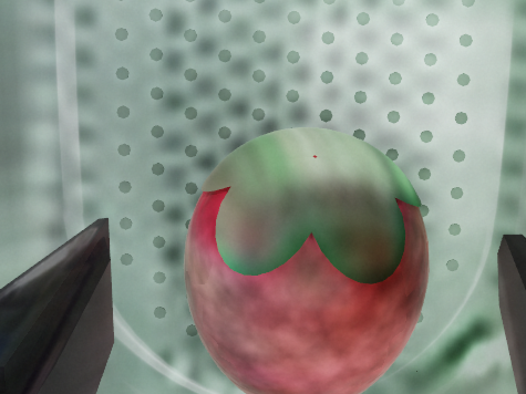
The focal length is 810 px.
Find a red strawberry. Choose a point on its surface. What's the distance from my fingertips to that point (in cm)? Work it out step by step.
Where the fingertips would meet: pixel (303, 251), depth ≈ 17.0 cm
Red strawberry: pixel (339, 310), depth ≈ 13.8 cm
Ahead = object depth - fingertip depth = 13.8 - 17.0 = -3.2 cm
Right of the fingertips ≈ 0.6 cm
Down from the fingertips ≈ 0.4 cm
Straight-line distance = √(ahead² + right² + down²) = √((-3.2)² + 0.6² + 0.4²) = 3.3 cm
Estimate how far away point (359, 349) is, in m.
0.14
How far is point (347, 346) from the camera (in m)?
0.14
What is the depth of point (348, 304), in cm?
13.9
